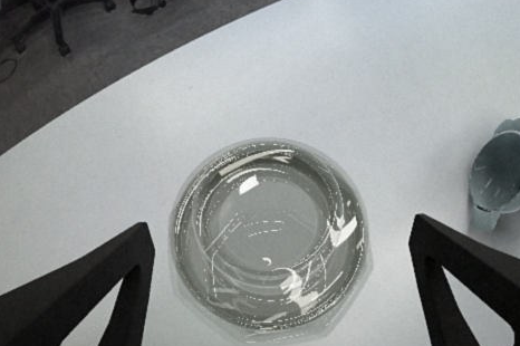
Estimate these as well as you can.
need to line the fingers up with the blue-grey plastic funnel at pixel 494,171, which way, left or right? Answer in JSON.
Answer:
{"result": "right"}
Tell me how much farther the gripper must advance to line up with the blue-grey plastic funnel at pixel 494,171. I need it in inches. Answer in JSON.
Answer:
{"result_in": 7.3}
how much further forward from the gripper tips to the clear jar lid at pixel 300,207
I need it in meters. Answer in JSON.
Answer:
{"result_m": 0.022}
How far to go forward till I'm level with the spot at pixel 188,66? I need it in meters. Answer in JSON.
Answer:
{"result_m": 0.305}
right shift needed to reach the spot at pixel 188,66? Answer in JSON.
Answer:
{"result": false}
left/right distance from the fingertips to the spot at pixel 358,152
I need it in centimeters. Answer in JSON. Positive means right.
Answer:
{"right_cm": 8.1}
